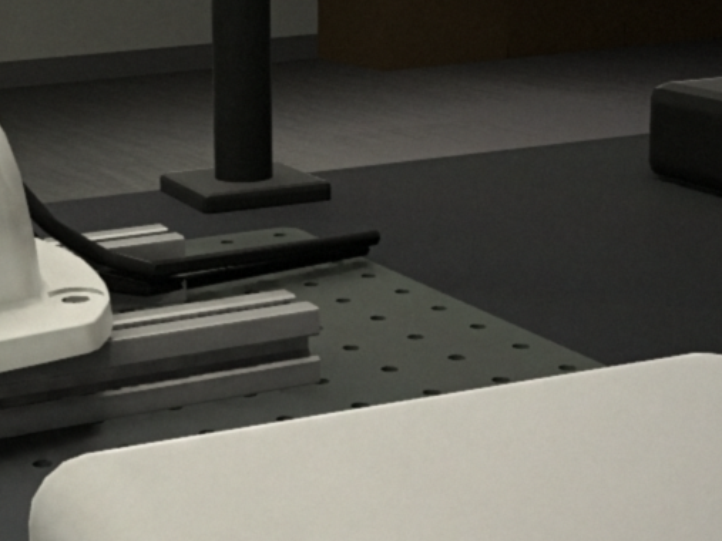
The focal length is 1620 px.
Tell me how far into the scene the surface at x=267, y=181 sits, measured from the camera. I'd say 81.6 cm.
Looking at this photo, what's the depth of the surface at x=191, y=395? Estimated at 49.4 cm.
Depth estimate for the surface at x=259, y=499, please. It's roughly 31.5 cm from the lens.
is the surface at x=94, y=251 more distant from the lens than the surface at x=217, y=10
Write 1 for yes and 0 for no. 0
depth of the surface at x=642, y=355 The camera is 58.3 cm from the surface at x=642, y=355.
